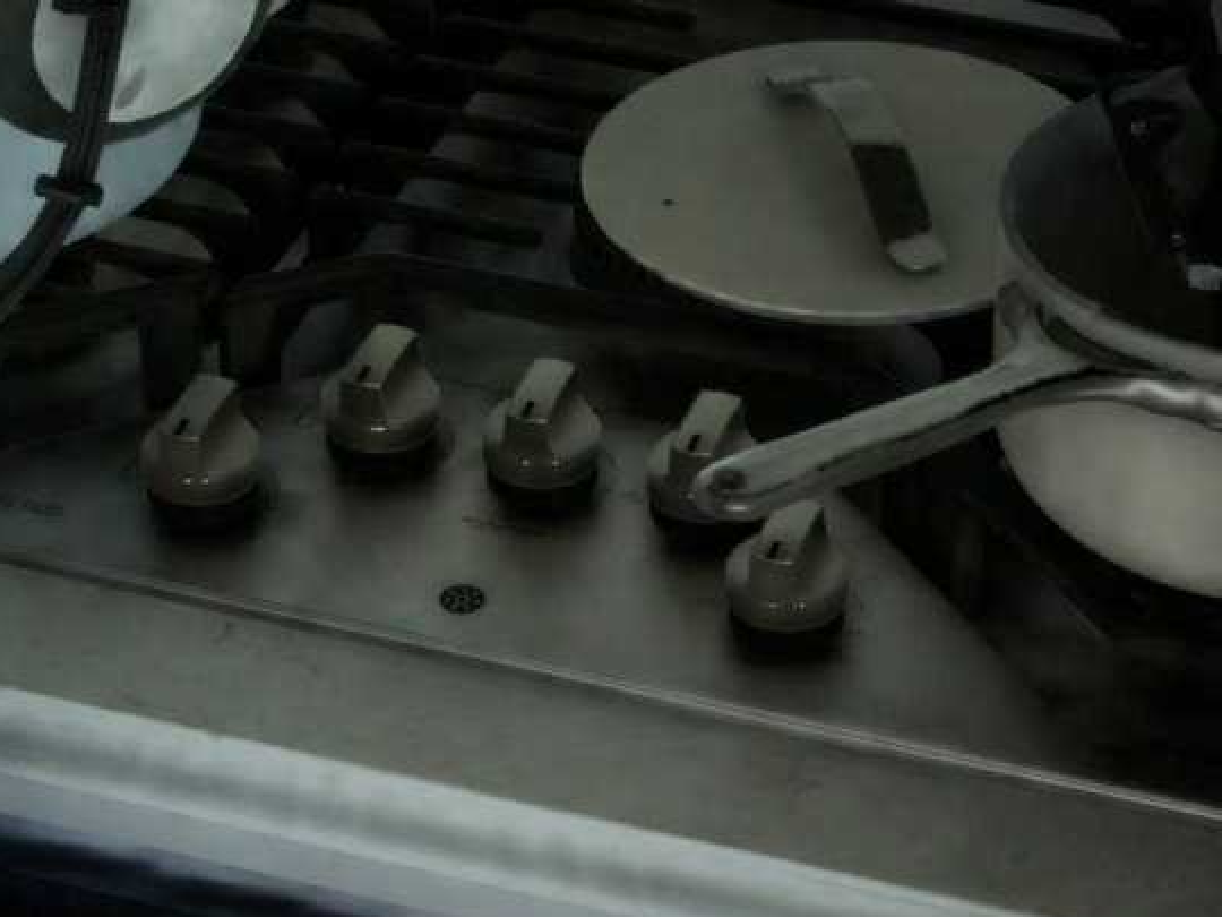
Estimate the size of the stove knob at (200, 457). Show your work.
Actual span ≈ 4.8 cm
Endpoints: (200, 374), (200, 504)
Apparent span = 504 - 374 = 130 px
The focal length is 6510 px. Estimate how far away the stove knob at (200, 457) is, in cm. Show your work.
Depth = focal length * actual span / apparent span = 6510 * 4.8 / 130 = 240.4 cm
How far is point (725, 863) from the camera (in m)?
2.164
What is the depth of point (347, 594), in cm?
227.4
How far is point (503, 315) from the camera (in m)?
2.372
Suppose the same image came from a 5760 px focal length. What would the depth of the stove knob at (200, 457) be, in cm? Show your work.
Depth = focal length * actual span / apparent span = 5760 * 4.8 / 130 = 212.7 cm
